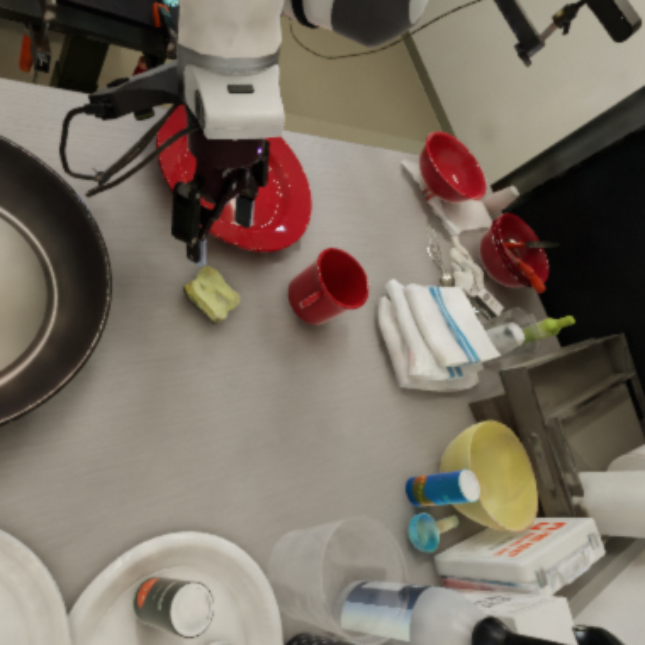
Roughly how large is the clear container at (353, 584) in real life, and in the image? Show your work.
Real size ≈ 14.5 cm
Edge pixels: (275, 543), (408, 599)
Size in pixels = √((408 − 275)² + (599 − 543)²) = 144 px
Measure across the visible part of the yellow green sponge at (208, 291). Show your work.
Real size ≈ 6.0 cm
Edge pixels: (195, 278), (228, 312)
Size in pixels = √((228 − 195)² + (312 − 278)²) = 47 px
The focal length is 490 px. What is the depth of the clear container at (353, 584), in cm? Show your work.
Distance from the camera = focal length × real size ÷ size in pixels = 490 × 14.5 ÷ 144 = 49.3 cm
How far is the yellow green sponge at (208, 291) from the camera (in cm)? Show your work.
Distance from the camera = focal length × real size ÷ size in pixels = 490 × 6.0 ÷ 47 = 62.6 cm
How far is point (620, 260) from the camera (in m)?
1.014
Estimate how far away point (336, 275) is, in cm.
72.2
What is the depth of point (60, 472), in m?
0.470
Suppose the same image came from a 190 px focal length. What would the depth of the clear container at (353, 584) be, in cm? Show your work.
Distance from the camera = focal length × real size ÷ size in pixels = 190 × 14.5 ÷ 144 = 19.1 cm
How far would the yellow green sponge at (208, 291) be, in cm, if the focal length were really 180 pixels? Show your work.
Distance from the camera = focal length × real size ÷ size in pixels = 180 × 6.0 ÷ 47 = 23.0 cm
